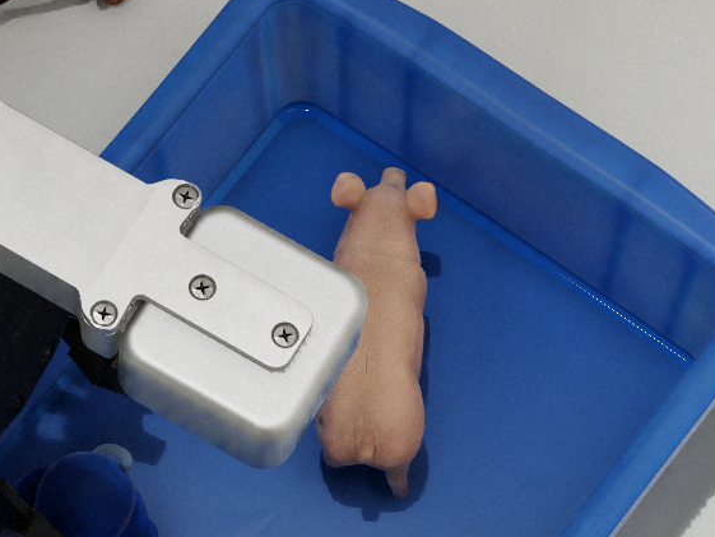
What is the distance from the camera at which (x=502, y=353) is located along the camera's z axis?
2.724ft

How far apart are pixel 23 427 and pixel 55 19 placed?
13.8cm

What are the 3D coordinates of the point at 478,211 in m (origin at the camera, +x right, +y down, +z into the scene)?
(0.037, -0.017, 0.844)

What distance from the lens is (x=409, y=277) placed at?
2.602ft

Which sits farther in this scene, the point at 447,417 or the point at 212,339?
the point at 447,417

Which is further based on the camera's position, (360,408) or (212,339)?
(360,408)

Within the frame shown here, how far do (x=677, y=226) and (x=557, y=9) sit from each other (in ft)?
0.43

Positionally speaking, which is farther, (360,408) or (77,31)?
(77,31)

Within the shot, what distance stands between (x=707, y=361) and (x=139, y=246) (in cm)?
22.2

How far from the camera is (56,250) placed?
0.58m

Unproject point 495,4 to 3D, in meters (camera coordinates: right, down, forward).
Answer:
(0.044, -0.083, 0.880)

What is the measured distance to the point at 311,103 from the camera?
858 millimetres

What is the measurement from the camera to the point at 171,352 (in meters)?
0.58

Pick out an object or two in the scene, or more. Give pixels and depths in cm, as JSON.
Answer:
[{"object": "pink pig doll", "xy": [391, 420], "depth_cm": 77.4}]

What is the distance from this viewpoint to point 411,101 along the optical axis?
0.81 meters

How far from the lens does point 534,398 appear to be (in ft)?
2.71

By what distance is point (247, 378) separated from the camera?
0.58m

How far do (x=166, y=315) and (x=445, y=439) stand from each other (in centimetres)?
24.9
